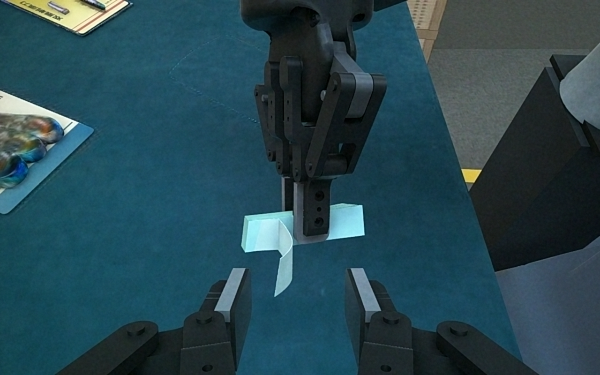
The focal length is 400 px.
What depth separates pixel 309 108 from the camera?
21.3 centimetres

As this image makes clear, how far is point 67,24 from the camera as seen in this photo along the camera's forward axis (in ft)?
1.896

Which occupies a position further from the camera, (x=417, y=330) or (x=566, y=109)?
(x=566, y=109)

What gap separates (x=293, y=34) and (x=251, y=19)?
0.024 meters

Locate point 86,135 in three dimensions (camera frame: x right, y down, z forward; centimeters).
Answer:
(-24.4, -6.0, 45.5)

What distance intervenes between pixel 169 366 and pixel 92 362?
0.069ft

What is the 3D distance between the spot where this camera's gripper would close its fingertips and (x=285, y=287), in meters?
0.032

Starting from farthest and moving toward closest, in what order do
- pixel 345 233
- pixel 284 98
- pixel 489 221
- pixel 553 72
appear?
1. pixel 489 221
2. pixel 553 72
3. pixel 345 233
4. pixel 284 98

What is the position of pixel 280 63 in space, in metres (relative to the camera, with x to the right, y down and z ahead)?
(-0.011, -0.068, 0.217)

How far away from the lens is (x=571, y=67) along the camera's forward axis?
0.517 metres

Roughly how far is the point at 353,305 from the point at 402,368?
5.2cm

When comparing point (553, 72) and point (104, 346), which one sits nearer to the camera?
point (104, 346)

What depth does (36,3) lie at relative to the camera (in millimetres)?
609

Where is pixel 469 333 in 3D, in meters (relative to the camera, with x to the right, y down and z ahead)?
(0.048, 0.041, 0.113)

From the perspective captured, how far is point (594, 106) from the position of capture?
0.451 m

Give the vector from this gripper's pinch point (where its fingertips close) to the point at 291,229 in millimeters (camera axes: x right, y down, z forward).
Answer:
(-4, -18, 81)

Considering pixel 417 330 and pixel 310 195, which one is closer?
pixel 417 330

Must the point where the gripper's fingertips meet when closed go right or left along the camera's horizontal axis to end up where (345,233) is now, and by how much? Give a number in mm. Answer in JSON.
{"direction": "right", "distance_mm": 30}

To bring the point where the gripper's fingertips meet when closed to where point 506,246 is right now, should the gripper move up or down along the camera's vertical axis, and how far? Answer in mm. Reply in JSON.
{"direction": "down", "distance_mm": 53}

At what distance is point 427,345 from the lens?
0.116 meters

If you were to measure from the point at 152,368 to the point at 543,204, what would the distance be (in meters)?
0.578

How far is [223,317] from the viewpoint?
12.2 centimetres

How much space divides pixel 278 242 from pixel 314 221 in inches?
0.98

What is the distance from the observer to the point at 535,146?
0.546 metres

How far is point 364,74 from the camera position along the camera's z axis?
0.181 meters

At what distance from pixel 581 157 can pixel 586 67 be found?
4.13 inches

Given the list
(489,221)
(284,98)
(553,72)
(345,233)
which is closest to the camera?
(284,98)
